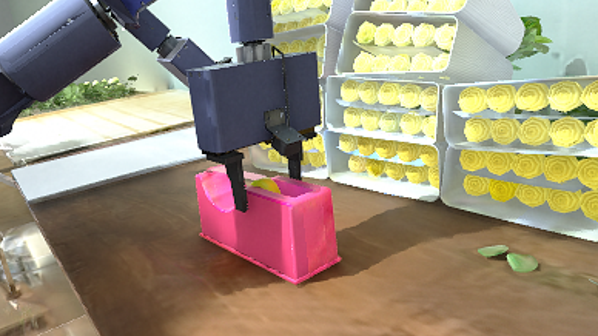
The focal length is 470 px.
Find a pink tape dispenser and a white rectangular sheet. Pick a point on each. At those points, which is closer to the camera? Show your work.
Pink tape dispenser: at (287, 241), depth ~ 49.2 cm
White rectangular sheet: at (31, 179), depth ~ 102.4 cm
Compare the depths: 49.2 < 102.4
Closer to the camera: pink tape dispenser
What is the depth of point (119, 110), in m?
1.987
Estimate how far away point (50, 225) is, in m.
0.776
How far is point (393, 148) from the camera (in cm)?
71.4
